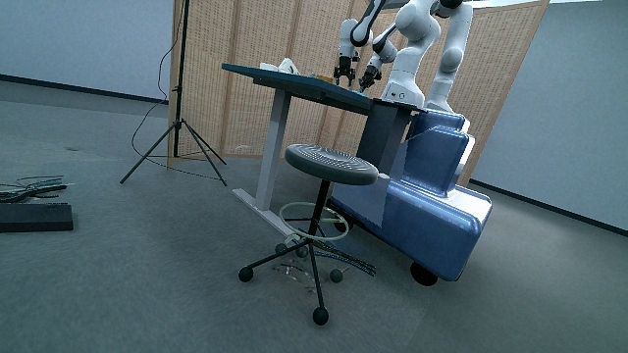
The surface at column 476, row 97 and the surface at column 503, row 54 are 0.34 m apart.
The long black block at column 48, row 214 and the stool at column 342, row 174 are 1.11 m apart.
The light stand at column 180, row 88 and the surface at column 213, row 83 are 0.33 m apart.
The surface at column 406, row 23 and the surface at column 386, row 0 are 0.28 m apart.
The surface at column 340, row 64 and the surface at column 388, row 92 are 0.43 m apart.
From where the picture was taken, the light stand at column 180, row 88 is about 1.39 m away.
